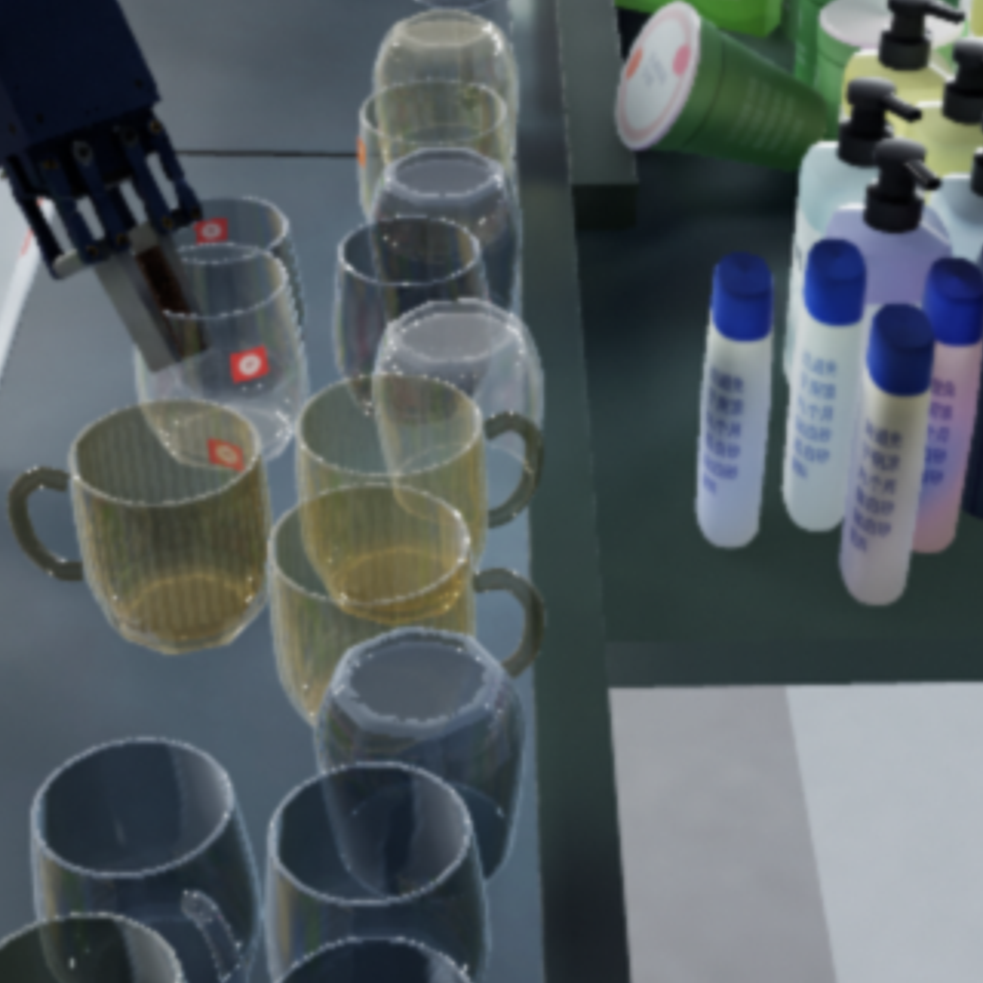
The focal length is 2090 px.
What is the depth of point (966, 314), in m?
0.998
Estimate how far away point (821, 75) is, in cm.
139.5
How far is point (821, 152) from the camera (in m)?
1.131
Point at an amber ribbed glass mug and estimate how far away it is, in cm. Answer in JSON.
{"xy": [161, 474], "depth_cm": 100.4}
